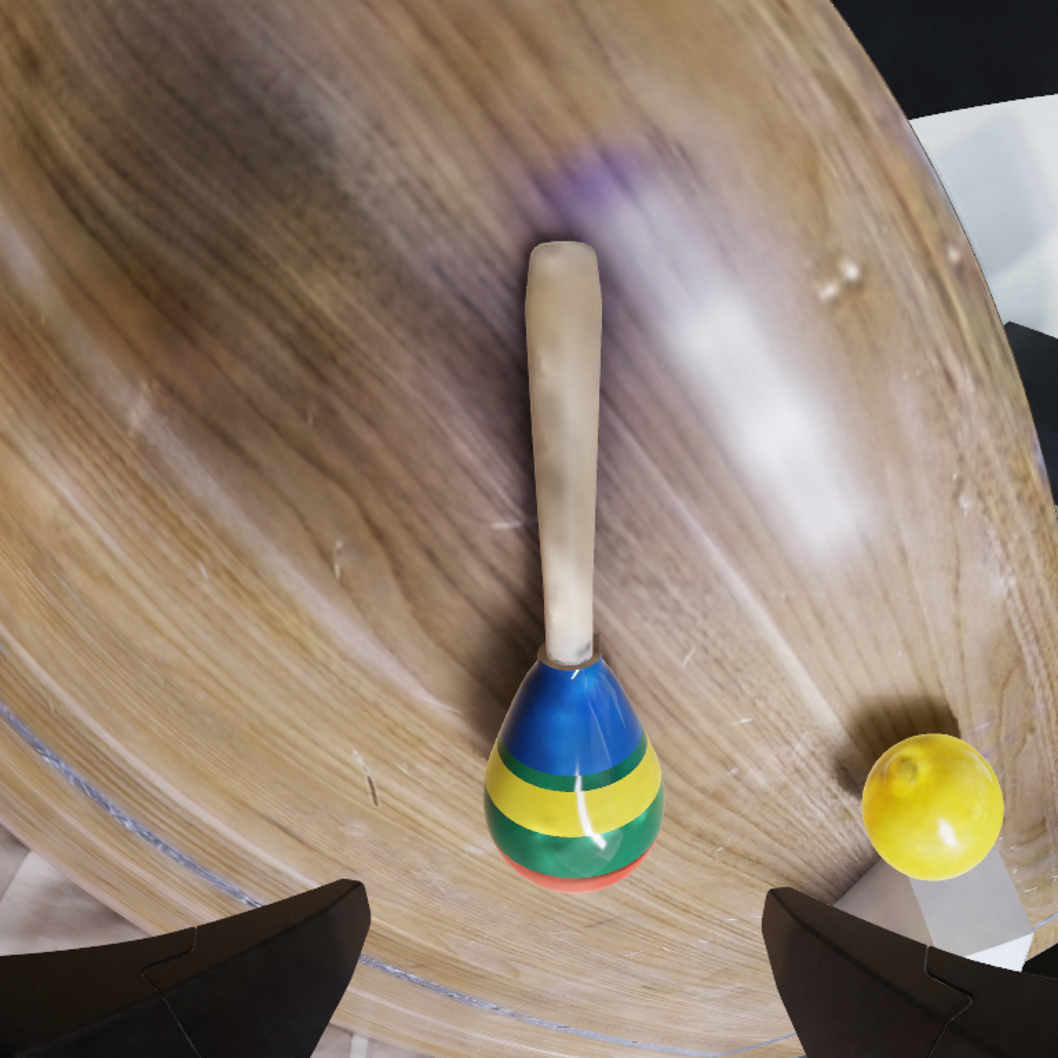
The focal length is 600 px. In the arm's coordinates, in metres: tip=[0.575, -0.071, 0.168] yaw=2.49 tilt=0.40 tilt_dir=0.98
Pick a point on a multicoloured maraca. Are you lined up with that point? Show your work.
Multicoloured maraca: at (554, 796)
Spot straight below the gripper: (565, 661)
Error right in the image ≈ -0.004 m
Error up in the image ≈ -0.032 m
Image right, in the arm's axes = (cos(yaw), sin(yaw)) = (cos(2.49), sin(2.49)) = (-0.795, 0.606)
Image up, in the arm's axes = (-sin(yaw), cos(yaw)) = (-0.606, -0.795)
Move = error right · image right + error up · image up = -0.004 · (-0.795, 0.606) + (-0.032) · (-0.606, -0.795) = (0.023, 0.023) m
New position = tip + move = (0.575, -0.071) + (0.023, 0.023) = (0.598, -0.048) m
Length of the move = √(0.023² + 0.023²) = 0.033 m
Lined up (within 0.02 m)? 0.033 ≥ 0.02, so no
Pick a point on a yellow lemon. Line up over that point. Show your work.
Yellow lemon: at (915, 787)
Spot straight below the gripper: (565, 661)
Error right in the image ≈ 0.120 m
Error up in the image ≈ -0.063 m
Image right, in the arm's axes = (cos(yaw), sin(yaw)) = (cos(2.49), sin(2.49)) = (-0.795, 0.606)
Image up, in the arm's axes = (-sin(yaw), cos(yaw)) = (-0.606, -0.795)
Move = error right · image right + error up · image up = 0.120 · (-0.795, 0.606) + (-0.063) · (-0.606, -0.795) = (-0.057, 0.123) m
New position = tip + move = (0.575, -0.071) + (-0.057, 0.123) = (0.518, 0.052) m
Length of the move = √((-0.057)² + 0.123²) = 0.136 m
Lined up already (within 0.02 m)? 0.136 ≥ 0.02, so no
